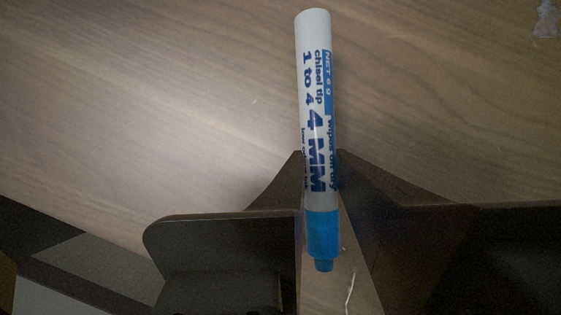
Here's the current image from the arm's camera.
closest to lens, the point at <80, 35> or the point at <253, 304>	point at <253, 304>
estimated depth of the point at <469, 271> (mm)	42
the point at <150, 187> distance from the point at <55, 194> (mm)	71
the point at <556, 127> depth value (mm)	144
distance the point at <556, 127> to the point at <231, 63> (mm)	227
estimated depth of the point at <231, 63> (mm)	146
